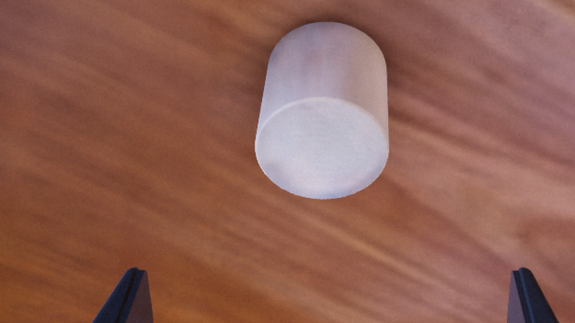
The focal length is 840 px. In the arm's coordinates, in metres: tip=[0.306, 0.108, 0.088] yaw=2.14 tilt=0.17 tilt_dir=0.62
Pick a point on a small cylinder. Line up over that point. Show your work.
Small cylinder: pixel (300, 132)
Spot straight below the gripper: (336, 108)
Gap right in the image ≈ -0.008 m
Gap up in the image ≈ -0.007 m
Image right, in the arm's axes = (cos(yaw), sin(yaw)) = (cos(2.14), sin(2.14)) = (-0.539, 0.842)
Image up, in the arm's axes = (-sin(yaw), cos(yaw)) = (-0.842, -0.539)
Move = gap right × image right + gap up × image up = -0.008 × (-0.539, 0.842) + (-0.007) × (-0.842, -0.539) = (0.010, -0.003) m
Target = tip + move = (0.306, 0.108) + (0.010, -0.003) = (0.316, 0.105) m
Distance to move = √(0.010² + (-0.003)²) = 0.010 m
Already lined up (within 0.02 m)? 0.010 < 0.02, so yes
